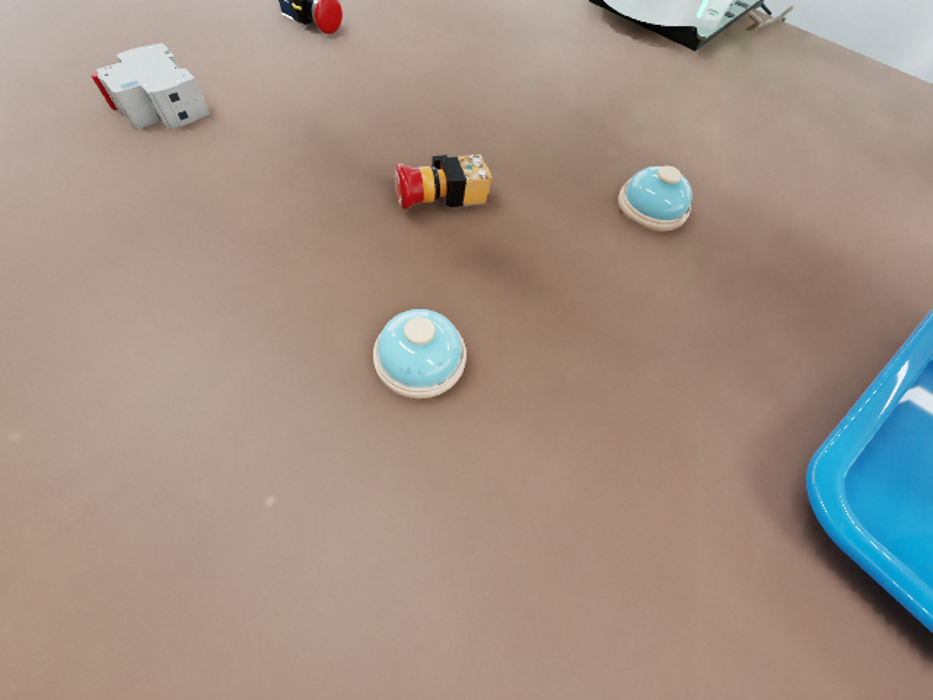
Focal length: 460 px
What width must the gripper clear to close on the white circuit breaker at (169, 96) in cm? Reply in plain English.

7.8 cm, roughly.

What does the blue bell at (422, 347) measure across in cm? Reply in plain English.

It's about 6.6 cm across.

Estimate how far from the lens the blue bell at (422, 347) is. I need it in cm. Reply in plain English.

Roughly 30.5 cm.

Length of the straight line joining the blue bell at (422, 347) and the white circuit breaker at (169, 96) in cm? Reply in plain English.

Roughly 36.1 cm.

